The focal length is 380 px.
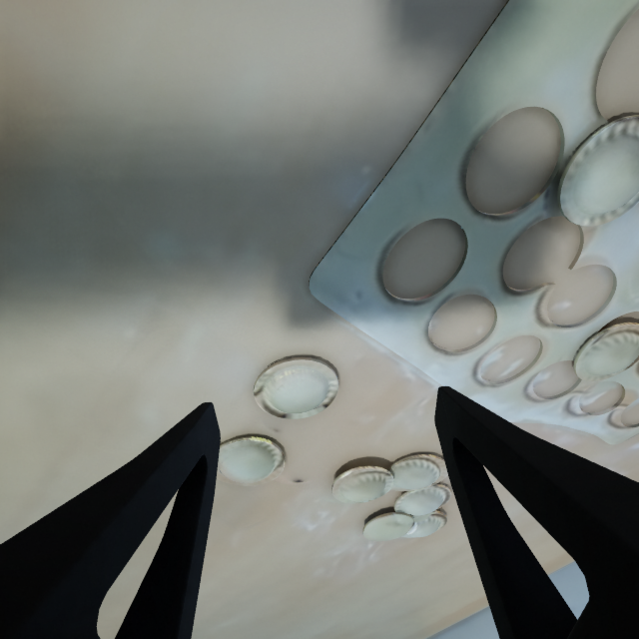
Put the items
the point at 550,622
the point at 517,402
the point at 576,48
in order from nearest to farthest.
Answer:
the point at 550,622
the point at 576,48
the point at 517,402

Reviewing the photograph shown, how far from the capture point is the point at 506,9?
13.4 centimetres

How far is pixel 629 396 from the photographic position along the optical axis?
285 millimetres

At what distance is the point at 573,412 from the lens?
0.938ft

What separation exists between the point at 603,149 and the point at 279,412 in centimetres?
20.5

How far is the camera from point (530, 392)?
26.3 centimetres

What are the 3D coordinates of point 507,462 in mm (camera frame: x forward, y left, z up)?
(75, -37, -28)

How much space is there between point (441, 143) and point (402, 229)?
38 millimetres

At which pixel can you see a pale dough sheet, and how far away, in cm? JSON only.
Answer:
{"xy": [523, 60], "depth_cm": 14.3}

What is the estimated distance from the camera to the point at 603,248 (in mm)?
200

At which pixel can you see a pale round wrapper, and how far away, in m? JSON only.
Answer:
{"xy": [591, 366], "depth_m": 0.245}

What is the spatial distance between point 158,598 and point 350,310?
0.466 feet

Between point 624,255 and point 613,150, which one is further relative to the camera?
point 624,255

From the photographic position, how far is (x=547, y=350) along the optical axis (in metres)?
0.24

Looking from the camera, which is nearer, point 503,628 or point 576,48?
point 503,628

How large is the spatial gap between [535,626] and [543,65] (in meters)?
0.18

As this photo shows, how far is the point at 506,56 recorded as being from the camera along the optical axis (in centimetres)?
14.1

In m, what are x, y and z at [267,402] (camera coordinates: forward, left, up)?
(0.226, 0.031, -0.049)

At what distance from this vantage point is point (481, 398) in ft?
0.85
